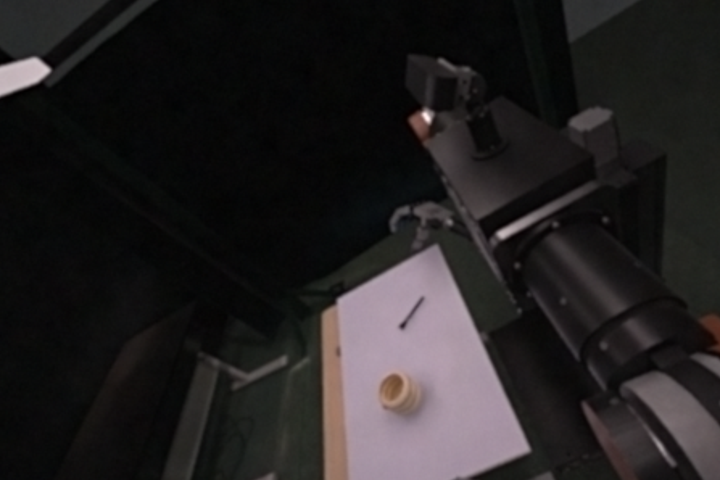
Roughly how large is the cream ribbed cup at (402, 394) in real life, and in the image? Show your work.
Physical span: about 12.9 cm
Edge pixels: (380, 383), (420, 403)
Span in the image = sqrt((420 - 380)^2 + (403 - 383)^2) = 45 px
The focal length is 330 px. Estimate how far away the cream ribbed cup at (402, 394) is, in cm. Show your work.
Distance = focal length * physical span / span in the image = 330 * 12.9 / 45 = 94.6 cm
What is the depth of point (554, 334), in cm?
126.0
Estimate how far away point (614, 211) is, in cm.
46.9
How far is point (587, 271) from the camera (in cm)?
39.7
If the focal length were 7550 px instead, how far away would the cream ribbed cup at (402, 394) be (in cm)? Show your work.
Distance = focal length * physical span / span in the image = 7550 * 12.9 / 45 = 2164.3 cm
